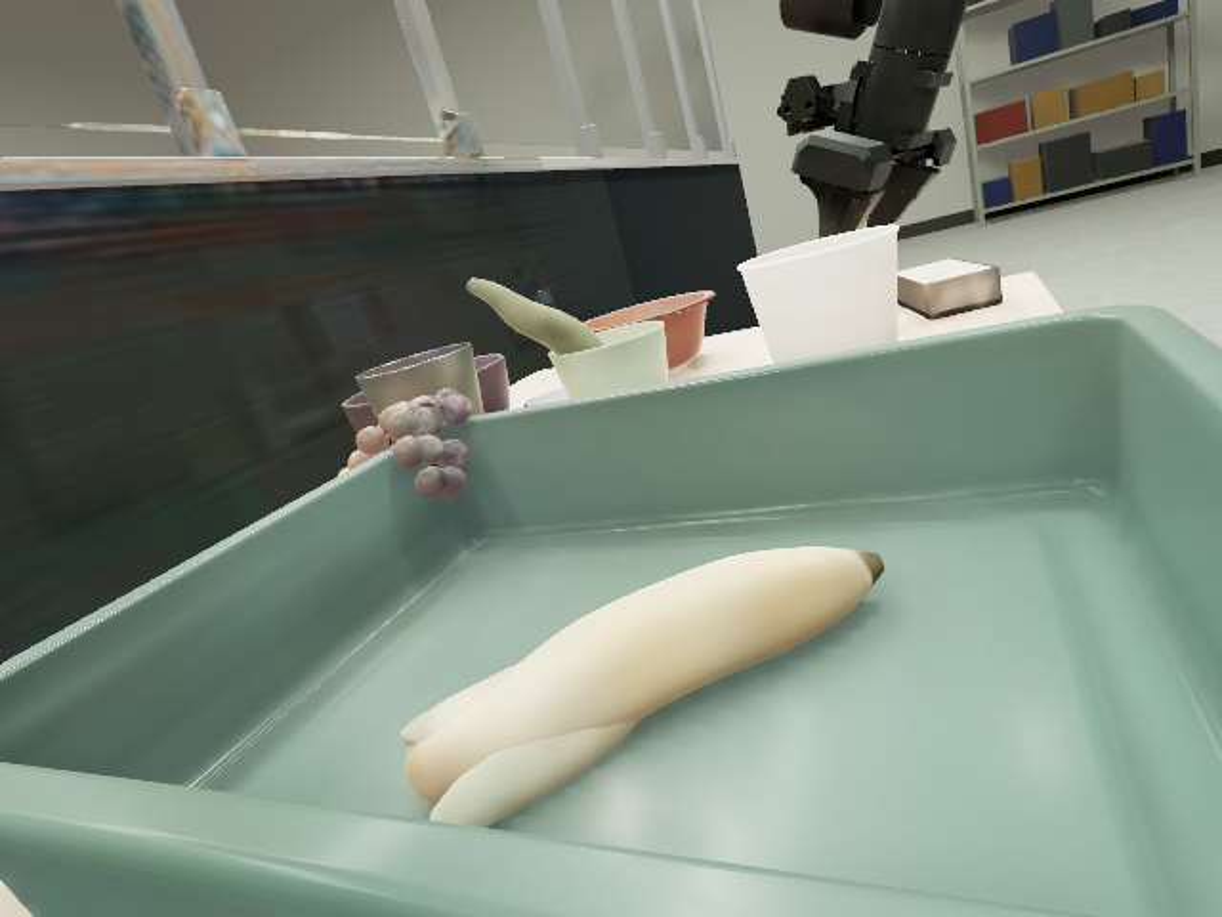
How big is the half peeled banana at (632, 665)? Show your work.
Real size ≈ 14.4 cm
Edge pixels: (416, 793), (831, 548)
Size in pixels = √((831 − 416)² + (793 − 548)²) = 482 px
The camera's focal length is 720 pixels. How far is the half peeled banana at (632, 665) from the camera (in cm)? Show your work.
Depth = focal length × real size ÷ size in pixels = 720 × 14.4 ÷ 482 = 21.5 cm
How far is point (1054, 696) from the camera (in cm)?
18.5
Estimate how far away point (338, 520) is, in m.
0.33
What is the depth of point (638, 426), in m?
0.35
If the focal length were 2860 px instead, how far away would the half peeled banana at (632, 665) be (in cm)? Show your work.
Depth = focal length × real size ÷ size in pixels = 2860 × 14.4 ÷ 482 = 85.4 cm
